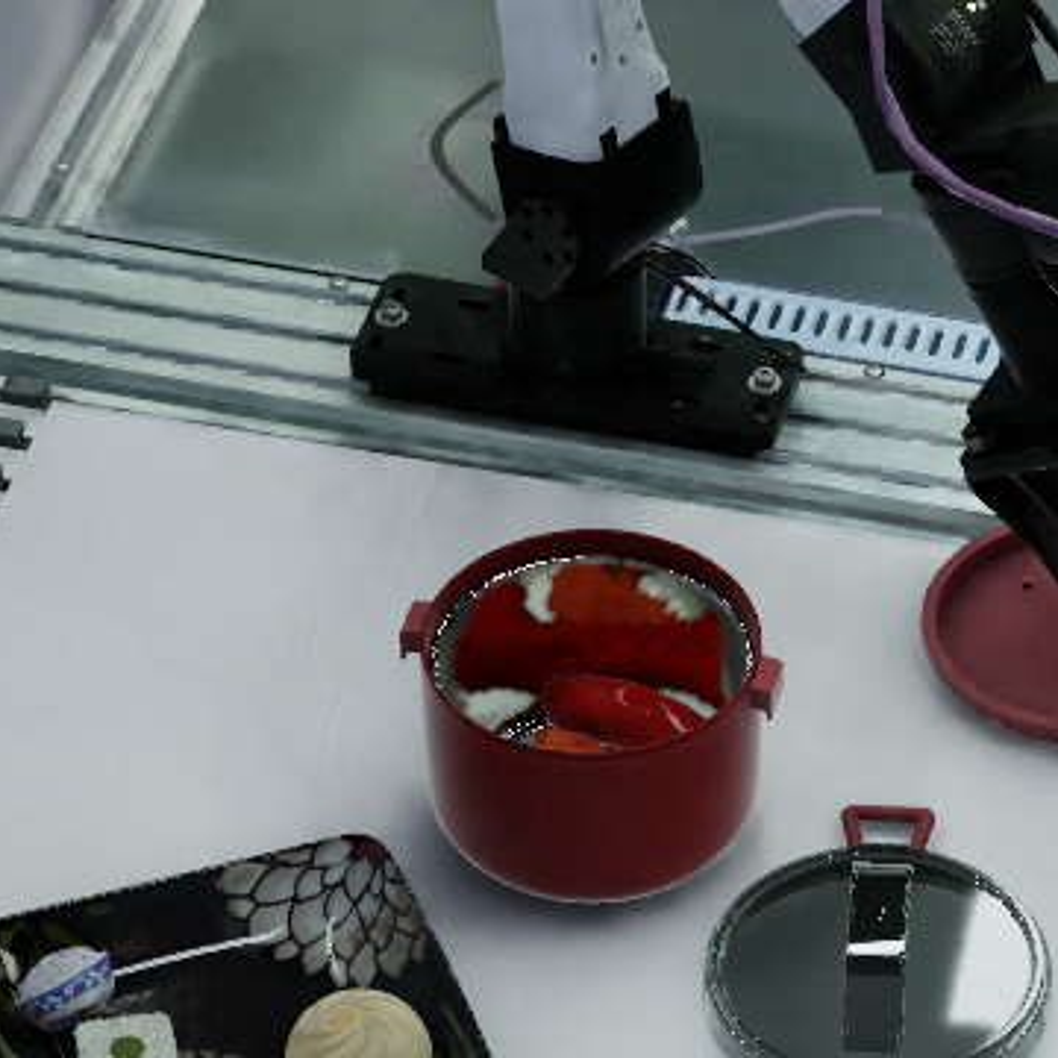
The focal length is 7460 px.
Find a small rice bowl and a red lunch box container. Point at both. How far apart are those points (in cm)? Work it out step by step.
Small rice bowl: pixel (80, 980), depth ≈ 306.9 cm
Red lunch box container: pixel (486, 759), depth ≈ 311.0 cm
Gap across the image ≈ 18.8 cm
Depth gap = 311.0 - 306.9 = 4.1 cm
Straight-line distance = √(gap across the image² + depth gap²) = √(18.8² + 4.1²) = 19.2 cm
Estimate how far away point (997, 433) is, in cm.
322.6
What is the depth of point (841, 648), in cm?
328.9
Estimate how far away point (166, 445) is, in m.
3.392
